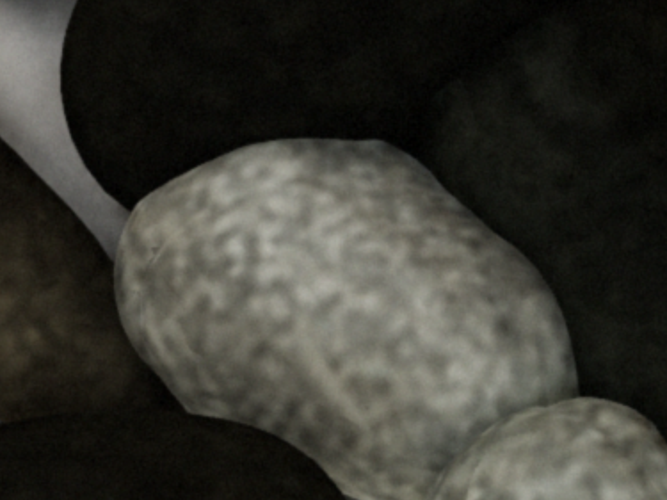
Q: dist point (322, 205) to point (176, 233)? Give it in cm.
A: 2.8 cm.
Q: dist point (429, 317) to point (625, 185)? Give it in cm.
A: 4.2 cm.
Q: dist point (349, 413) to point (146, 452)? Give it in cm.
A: 4.1 cm.
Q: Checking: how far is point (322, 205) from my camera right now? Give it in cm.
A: 35.3 cm.
